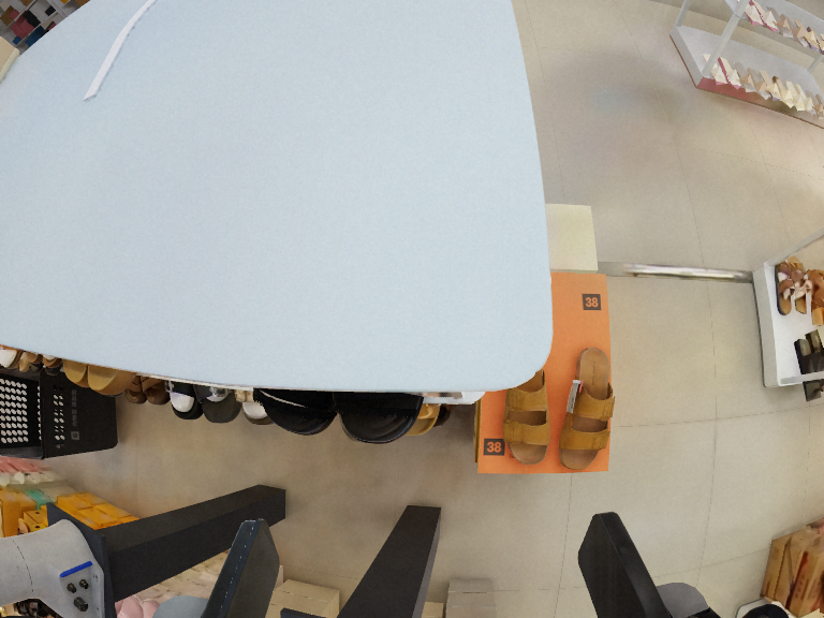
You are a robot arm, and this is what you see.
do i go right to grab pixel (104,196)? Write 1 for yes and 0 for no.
0
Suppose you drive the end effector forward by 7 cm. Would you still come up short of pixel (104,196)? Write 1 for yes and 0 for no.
1
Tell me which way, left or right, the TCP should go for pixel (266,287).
left
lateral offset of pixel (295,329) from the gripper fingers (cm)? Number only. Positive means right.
-4.5
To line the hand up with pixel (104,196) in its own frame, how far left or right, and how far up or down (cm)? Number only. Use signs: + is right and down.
(-17.9, -9.8)
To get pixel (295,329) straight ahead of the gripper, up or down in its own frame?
up
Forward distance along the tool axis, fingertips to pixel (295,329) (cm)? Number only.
4.4
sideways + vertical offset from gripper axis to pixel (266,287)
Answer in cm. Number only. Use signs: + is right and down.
(-5.8, -5.4)
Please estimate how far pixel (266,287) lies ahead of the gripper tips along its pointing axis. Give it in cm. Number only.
5.4
